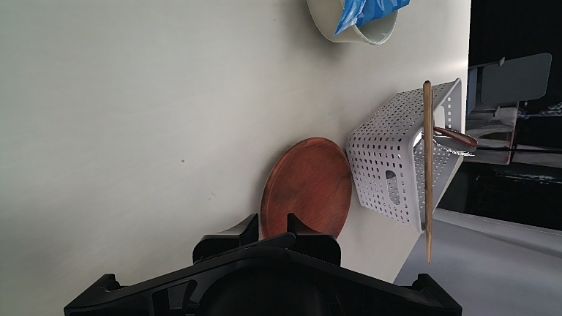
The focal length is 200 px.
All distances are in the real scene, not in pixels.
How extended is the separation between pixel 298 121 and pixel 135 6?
6.32 inches

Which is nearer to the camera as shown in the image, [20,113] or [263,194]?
[20,113]

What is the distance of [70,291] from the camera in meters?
0.120

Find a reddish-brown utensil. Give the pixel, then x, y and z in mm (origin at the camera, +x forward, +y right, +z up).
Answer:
[465, 139], at (341, 323, 33)

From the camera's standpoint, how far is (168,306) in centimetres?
8.5

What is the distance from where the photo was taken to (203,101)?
157mm

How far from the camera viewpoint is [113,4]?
0.119 m

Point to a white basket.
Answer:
(406, 182)

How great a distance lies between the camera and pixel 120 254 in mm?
134

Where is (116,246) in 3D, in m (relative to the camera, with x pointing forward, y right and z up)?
(0.132, -0.111, -0.060)

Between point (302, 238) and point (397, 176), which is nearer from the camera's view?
point (302, 238)

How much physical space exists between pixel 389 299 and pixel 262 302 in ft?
0.200

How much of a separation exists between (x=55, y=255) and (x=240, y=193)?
0.120 m

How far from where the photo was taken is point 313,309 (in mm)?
66

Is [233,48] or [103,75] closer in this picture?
[103,75]

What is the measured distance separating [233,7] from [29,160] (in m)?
0.171

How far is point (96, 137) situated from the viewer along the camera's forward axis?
121 millimetres

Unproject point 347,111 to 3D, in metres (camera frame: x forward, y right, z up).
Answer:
(0.280, 0.095, 0.067)

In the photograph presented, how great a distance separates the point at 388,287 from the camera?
0.082m
